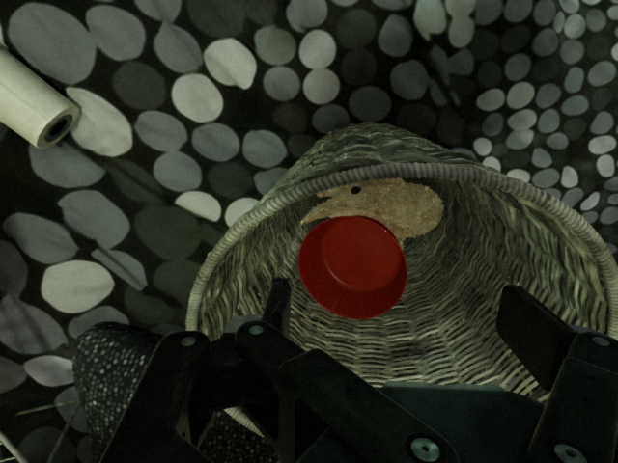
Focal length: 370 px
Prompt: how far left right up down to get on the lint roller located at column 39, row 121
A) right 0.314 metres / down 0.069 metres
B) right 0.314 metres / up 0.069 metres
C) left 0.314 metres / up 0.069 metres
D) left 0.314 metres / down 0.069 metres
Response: C)

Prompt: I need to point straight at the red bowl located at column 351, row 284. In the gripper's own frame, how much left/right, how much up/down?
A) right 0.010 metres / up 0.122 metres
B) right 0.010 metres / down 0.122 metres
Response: B)

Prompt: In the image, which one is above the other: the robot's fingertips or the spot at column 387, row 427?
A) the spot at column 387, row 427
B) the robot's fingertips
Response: B)

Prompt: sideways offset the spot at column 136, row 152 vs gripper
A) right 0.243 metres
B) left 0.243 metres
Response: B)

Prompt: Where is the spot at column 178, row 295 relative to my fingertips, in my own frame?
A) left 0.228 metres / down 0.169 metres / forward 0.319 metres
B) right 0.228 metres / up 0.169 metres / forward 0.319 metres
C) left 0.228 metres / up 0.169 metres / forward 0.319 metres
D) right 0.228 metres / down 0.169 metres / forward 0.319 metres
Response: A)

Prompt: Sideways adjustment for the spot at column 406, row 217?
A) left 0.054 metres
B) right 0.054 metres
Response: B)

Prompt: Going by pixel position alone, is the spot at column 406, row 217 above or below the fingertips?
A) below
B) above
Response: B)

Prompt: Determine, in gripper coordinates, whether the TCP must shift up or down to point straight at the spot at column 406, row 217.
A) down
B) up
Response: A)

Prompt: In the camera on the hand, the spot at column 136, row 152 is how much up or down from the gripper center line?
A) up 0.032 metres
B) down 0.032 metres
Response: A)

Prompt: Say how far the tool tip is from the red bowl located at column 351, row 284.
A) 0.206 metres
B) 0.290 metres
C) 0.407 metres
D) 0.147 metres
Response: B)

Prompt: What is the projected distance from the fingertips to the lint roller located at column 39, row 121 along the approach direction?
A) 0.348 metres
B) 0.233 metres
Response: B)

